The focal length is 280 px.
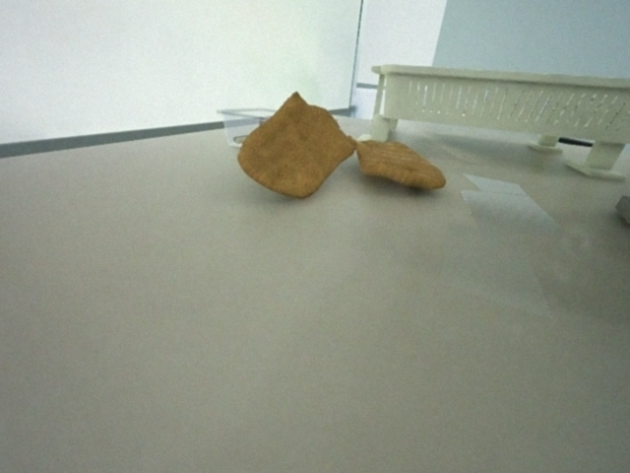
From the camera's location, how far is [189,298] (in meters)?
0.111

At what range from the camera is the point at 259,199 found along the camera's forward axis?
0.678 feet

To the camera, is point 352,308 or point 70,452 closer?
point 70,452

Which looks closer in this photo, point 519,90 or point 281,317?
point 281,317

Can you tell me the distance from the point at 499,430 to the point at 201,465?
7.6cm

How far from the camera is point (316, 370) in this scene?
0.087m

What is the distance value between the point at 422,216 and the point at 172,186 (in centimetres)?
19.0

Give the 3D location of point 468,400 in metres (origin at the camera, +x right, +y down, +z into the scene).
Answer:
(0.045, 0.048, 0.082)

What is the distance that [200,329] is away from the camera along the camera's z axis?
97 mm

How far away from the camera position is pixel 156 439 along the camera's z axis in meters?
0.067

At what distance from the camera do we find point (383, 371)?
0.290 ft

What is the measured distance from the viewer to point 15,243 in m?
0.135

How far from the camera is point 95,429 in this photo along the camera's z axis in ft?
0.225

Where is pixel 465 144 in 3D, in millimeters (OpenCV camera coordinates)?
(277, -170, 514)

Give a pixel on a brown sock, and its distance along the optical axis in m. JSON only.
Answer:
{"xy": [311, 139], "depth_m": 0.264}

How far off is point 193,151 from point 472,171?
1.074 ft

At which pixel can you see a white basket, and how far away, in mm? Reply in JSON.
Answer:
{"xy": [587, 100], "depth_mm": 326}

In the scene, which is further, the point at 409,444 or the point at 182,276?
the point at 182,276

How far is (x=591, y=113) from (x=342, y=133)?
30.5cm
